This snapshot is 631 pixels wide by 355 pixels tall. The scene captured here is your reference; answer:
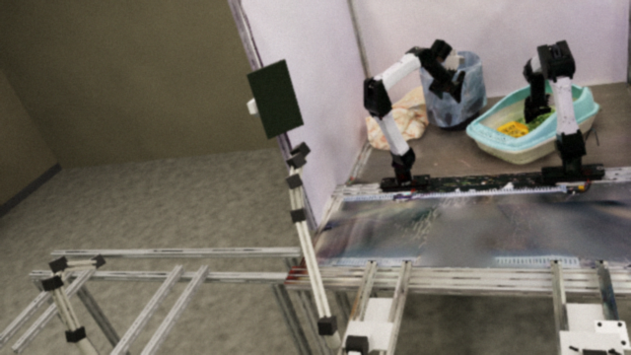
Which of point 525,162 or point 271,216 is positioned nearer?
point 525,162

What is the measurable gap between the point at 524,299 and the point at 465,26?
131.7 centimetres

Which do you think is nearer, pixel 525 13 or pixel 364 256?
pixel 364 256

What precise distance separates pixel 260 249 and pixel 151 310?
45.3cm

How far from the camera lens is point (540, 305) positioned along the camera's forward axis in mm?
2350

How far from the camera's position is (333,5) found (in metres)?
2.357

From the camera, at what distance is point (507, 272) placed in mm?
1560

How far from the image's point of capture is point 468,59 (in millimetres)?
2325

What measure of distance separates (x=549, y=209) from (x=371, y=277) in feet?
2.141

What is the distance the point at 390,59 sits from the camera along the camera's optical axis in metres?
2.644

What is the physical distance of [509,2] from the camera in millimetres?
2324

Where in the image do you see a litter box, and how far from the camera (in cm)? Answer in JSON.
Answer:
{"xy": [513, 156], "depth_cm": 197.2}

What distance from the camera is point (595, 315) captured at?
4.372 feet

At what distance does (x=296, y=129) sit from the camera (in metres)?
1.929

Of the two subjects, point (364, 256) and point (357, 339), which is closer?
point (357, 339)

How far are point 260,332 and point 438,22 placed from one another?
1.805 m

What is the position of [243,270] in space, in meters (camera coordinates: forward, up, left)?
(3.189, -0.579, 0.450)

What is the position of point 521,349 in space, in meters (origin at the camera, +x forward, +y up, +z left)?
(2.184, -0.732, -0.875)
